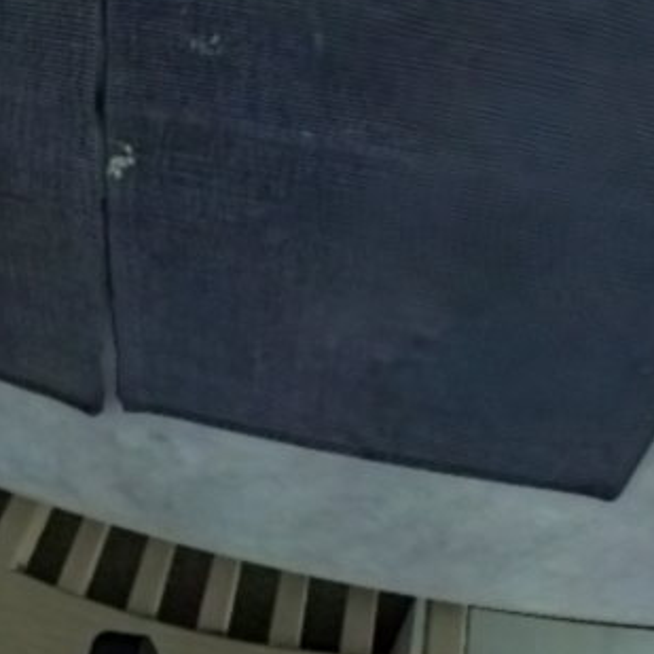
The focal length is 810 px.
Which one is more in the foreground, the spot at pixel 301,216 or the spot at pixel 79,350?
the spot at pixel 301,216
Given the spot at pixel 547,269 and the spot at pixel 223,597, return the one farther from the camera.
the spot at pixel 223,597
Tell me the distance from the camera to the spot at pixel 20,183.
16.8 in
Determine whether the spot at pixel 337,282 is positioned at a distance of less than 22 in from the camera.
yep
